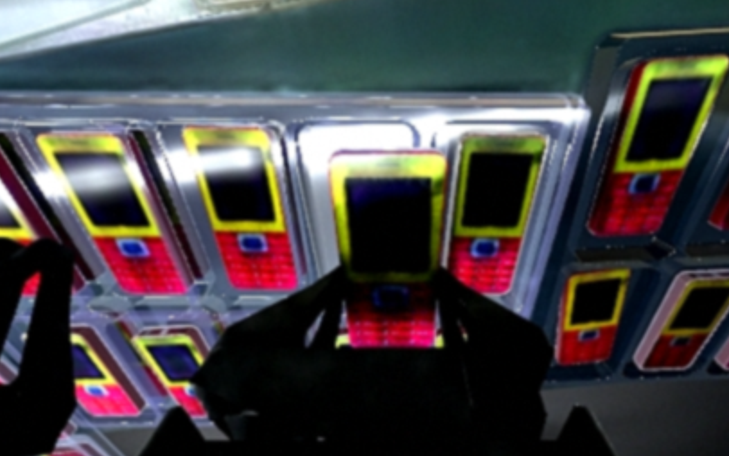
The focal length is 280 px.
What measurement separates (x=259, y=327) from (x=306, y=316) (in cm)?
1.7

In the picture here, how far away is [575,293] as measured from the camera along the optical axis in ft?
0.738

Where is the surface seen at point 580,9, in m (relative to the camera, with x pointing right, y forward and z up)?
(0.129, 0.148, 0.129)

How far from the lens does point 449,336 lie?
128 millimetres

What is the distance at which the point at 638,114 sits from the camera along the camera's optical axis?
0.511 feet

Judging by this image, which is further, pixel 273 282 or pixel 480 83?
pixel 273 282

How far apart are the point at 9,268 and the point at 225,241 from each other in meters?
0.091

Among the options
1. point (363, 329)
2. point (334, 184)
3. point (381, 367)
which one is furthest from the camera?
point (363, 329)

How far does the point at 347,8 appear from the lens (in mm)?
165

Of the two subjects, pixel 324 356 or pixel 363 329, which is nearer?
pixel 324 356

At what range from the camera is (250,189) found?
7.54 inches

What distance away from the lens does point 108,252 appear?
0.228m

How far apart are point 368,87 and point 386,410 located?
18.0 cm

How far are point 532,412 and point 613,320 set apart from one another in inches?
9.75

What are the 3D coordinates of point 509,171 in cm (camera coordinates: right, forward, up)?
(9.3, 16.3, 3.5)

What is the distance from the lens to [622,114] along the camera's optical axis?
16.2 cm

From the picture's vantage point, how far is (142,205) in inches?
8.12
